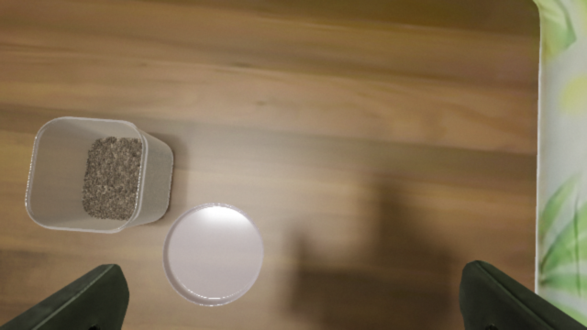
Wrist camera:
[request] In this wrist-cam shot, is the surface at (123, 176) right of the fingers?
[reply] nope
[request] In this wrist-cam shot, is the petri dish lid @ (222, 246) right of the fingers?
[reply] nope
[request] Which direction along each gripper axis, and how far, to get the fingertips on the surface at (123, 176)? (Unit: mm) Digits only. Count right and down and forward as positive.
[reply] [-160, 93, 193]
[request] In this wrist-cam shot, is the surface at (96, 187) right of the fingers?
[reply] nope
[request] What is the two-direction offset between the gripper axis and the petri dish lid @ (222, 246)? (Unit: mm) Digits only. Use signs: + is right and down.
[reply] [-67, 151]
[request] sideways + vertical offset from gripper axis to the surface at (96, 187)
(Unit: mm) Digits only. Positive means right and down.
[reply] [-184, 101]
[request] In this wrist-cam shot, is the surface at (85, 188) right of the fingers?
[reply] nope
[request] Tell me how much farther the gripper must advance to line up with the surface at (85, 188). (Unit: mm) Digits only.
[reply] 187
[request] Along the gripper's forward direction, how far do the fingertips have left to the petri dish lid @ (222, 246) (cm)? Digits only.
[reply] 16.2
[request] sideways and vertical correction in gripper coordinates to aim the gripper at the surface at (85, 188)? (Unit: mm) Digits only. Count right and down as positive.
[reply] [-194, 102]
